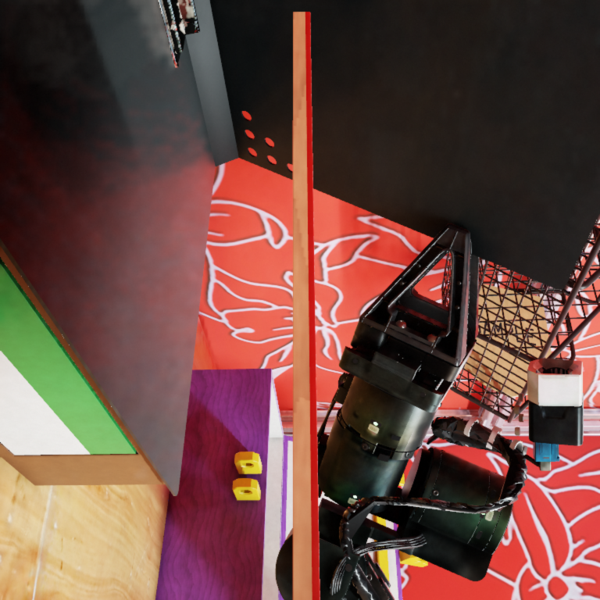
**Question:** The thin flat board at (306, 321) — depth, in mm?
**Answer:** 103 millimetres.

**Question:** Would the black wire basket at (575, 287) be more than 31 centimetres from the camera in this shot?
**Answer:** Yes.

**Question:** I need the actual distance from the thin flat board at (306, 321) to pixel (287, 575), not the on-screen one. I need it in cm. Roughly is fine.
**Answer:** 37 centimetres.

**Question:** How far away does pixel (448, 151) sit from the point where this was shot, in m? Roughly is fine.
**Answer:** 0.36 metres.

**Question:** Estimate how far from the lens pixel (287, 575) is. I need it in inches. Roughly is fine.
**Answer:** 17 inches.

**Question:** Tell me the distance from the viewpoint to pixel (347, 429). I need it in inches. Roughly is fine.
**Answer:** 18 inches.

